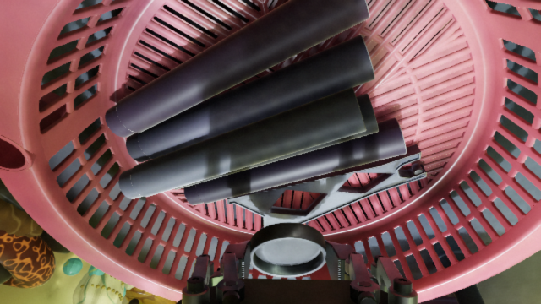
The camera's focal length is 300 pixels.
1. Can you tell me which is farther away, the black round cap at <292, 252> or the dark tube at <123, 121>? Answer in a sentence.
Of the black round cap at <292, 252> and the dark tube at <123, 121>, the one farther from the camera is the black round cap.
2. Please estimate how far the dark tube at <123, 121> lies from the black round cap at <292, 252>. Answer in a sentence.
The distance of the dark tube at <123, 121> from the black round cap at <292, 252> is about 14.5 centimetres.
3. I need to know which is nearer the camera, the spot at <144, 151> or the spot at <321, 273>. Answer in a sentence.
In this photo, of the spot at <144, 151> and the spot at <321, 273>, the one closer to the camera is the spot at <144, 151>.
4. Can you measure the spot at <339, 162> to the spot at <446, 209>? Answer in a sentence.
The straight-line distance between the spot at <339, 162> and the spot at <446, 209> is 14.6 centimetres.
